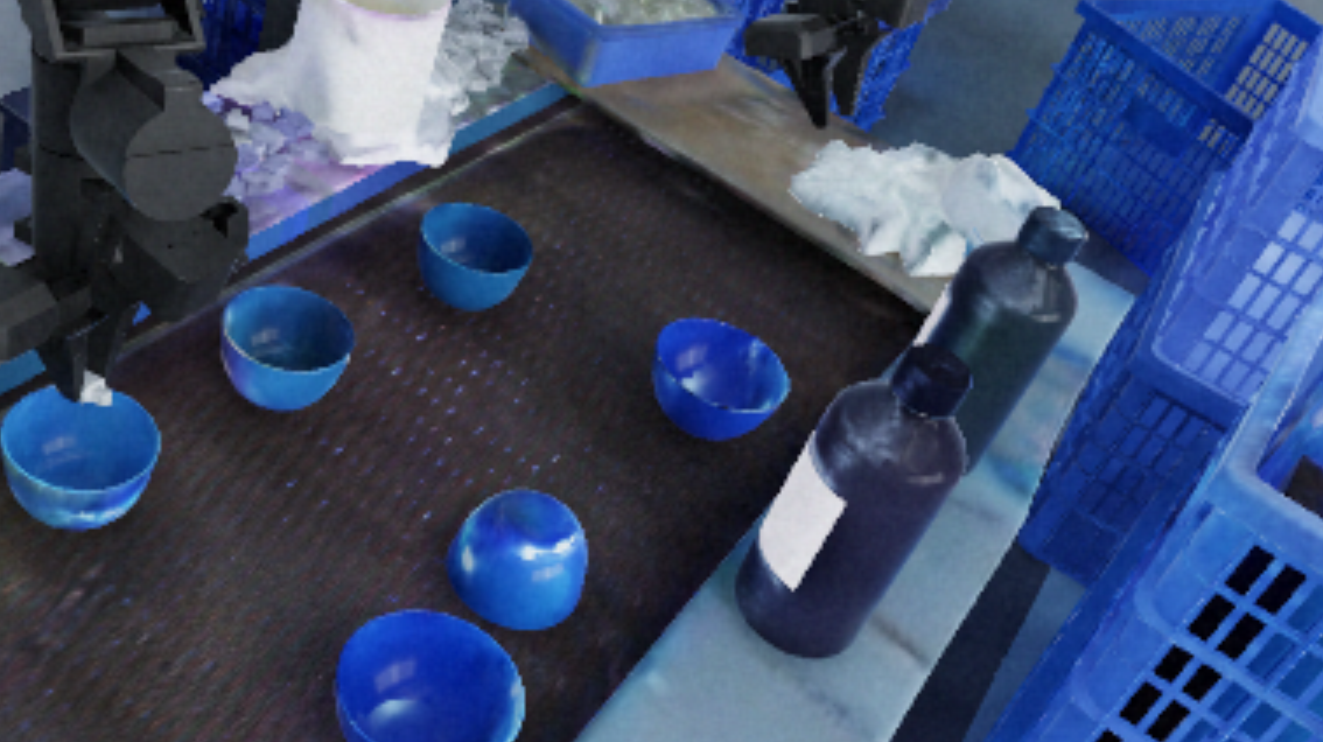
<question>Give me the width of the dark bottle near (806, 610), please. Answer in centimeters. Roughly is fine.</question>
<answer>8 cm</answer>
<question>Which one is more distant from the lens: the long flat board near (726, 127) or the blue crate near (1237, 253)?</question>
<answer>The blue crate</answer>
<question>camera to the blue bowl near (82, 463) distance pls
Answer in centimeters. Roughly is fine.</question>
<answer>89 cm</answer>
<question>From this vantage point, how far off is the dark bottle near (806, 610)? Answer in centimeters. Roughly is fine.</question>
<answer>88 cm</answer>
